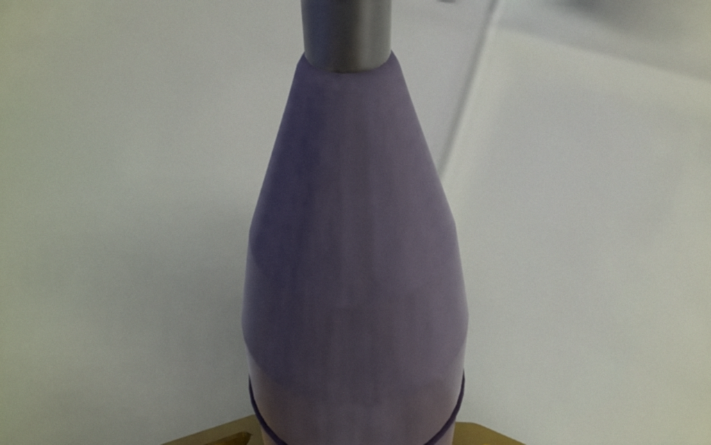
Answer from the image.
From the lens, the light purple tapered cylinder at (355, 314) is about 4.7 centimeters away.
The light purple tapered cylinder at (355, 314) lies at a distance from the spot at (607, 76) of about 22.7 centimeters.
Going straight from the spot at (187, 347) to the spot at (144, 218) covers 4.7 centimeters.
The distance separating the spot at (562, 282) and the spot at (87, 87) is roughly 18.1 centimeters.
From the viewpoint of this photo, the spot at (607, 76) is 24.3 centimeters away.
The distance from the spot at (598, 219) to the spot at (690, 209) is 3.4 centimeters.
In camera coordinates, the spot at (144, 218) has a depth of 21.4 centimeters.
